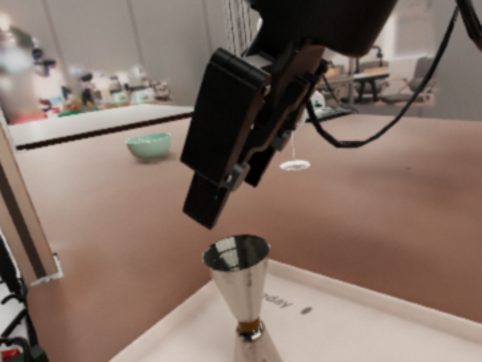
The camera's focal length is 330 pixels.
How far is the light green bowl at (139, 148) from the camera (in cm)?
95.8
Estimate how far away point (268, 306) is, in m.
0.346
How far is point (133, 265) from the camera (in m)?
0.458
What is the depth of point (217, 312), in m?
0.347
